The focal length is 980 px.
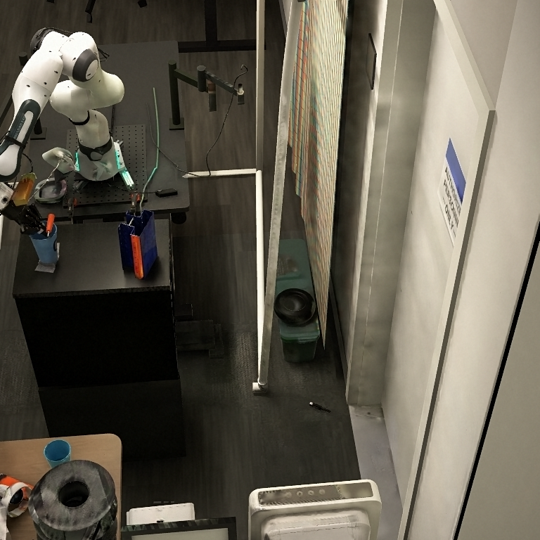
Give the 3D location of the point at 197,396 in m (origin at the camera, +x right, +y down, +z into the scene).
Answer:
(-0.300, 0.523, 4.019)

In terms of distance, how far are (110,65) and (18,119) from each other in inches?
53.53

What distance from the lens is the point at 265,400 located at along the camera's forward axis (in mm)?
4009

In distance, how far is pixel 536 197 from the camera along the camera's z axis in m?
1.60

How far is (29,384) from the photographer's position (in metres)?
4.06

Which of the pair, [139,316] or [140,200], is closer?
[139,316]

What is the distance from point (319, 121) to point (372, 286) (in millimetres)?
697

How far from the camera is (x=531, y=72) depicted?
1597 millimetres

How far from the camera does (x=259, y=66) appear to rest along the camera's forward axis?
14.941ft

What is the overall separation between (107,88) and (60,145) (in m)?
0.55

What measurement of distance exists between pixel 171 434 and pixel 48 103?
4.705ft

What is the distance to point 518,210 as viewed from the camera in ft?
5.58

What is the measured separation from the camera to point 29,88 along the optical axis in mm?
2909

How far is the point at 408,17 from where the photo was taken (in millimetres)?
2721

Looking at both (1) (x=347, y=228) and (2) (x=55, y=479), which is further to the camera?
(1) (x=347, y=228)

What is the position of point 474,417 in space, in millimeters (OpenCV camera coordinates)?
(433, 312, 2069)

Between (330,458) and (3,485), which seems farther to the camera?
(330,458)
